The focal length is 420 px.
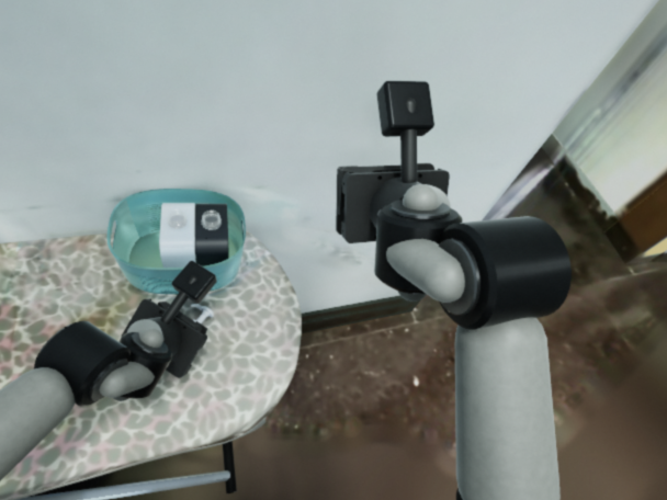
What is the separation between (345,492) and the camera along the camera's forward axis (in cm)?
116.6

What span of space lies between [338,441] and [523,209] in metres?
1.32

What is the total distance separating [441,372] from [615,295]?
0.90 m

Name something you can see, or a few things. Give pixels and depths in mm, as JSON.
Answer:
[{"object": "white square dispenser", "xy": [174, 242], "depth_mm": 634}]

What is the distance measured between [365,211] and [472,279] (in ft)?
0.56

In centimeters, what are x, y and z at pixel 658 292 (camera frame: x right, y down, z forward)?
(138.6, 18.0, 179.0)

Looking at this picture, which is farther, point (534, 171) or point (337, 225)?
point (534, 171)

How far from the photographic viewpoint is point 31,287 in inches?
25.95

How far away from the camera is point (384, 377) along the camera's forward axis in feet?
4.48

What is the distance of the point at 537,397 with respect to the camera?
0.24 m

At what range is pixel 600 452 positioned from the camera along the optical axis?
1.36m

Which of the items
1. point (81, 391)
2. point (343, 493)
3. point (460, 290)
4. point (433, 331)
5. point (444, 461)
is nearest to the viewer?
point (460, 290)

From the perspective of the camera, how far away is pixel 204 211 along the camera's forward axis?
2.216ft

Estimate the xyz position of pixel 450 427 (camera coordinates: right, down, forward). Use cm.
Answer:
(36.8, 55.6, 131.8)

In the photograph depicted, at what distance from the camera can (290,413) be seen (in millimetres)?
1253

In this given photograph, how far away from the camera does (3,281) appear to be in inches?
25.83

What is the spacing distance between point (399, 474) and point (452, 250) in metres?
1.18

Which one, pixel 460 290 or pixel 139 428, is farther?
pixel 139 428
